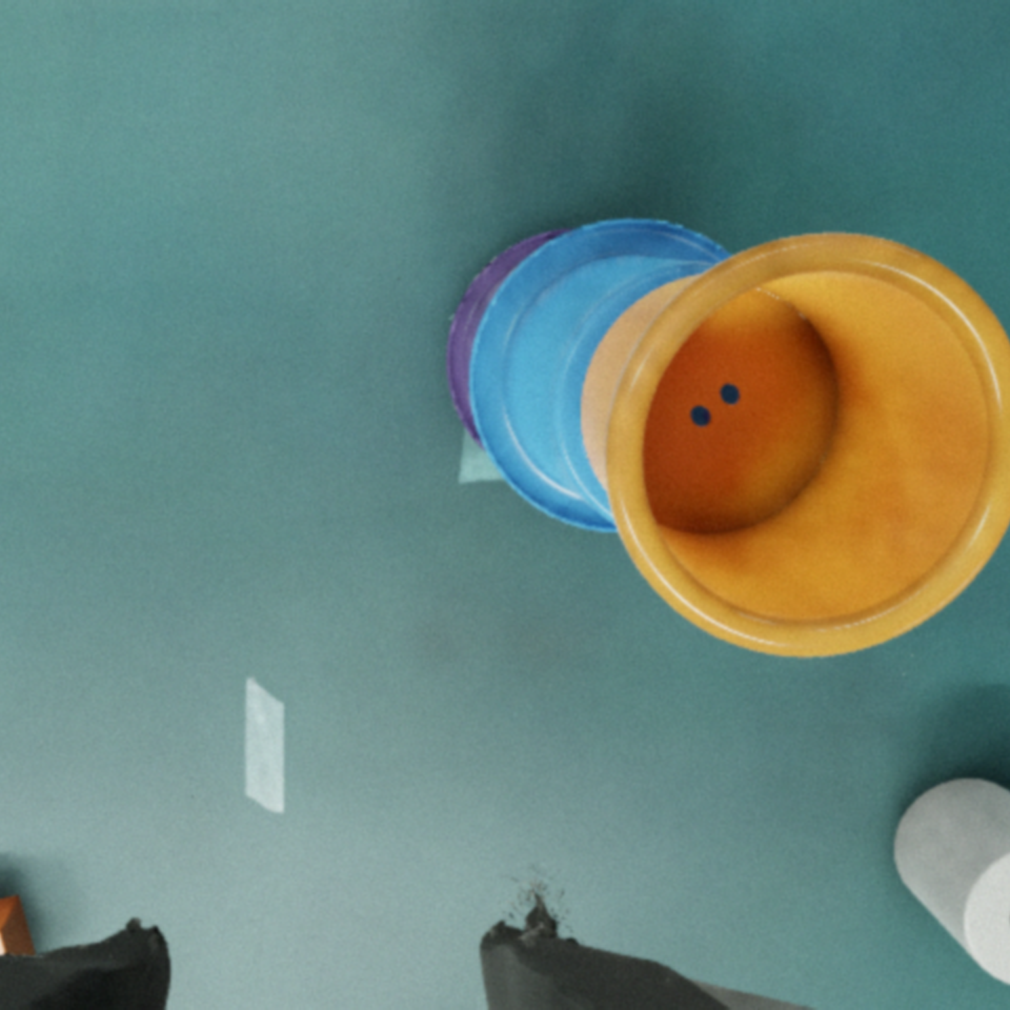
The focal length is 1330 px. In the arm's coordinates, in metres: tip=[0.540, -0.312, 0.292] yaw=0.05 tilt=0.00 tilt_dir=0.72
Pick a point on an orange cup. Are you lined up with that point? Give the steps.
Orange cup: at (830, 533)
Going straight down, the gripper lands at: (333, 536)
Error right in the picture: about 0.085 m
Error up in the picture: about 0.034 m
Picture right, in the arm's axes = (cos(yaw), sin(yaw)) = (cos(0.05), sin(0.05)) = (0.999, 0.050)
Picture up, in the arm's axes = (-sin(yaw), cos(yaw)) = (-0.050, 0.999)
Move = error right * picture right + error up * picture up = 0.085 * (0.999, 0.050) + 0.034 * (-0.050, 0.999) = (0.083, 0.038) m
Target = tip + move = (0.540, -0.312) + (0.083, 0.038) = (0.623, -0.274) m
Length of the move = sqrt(0.083^2 + 0.038^2) = 0.091 m
Lined up (within 0.02 m)? 0.091 >= 0.02, so no
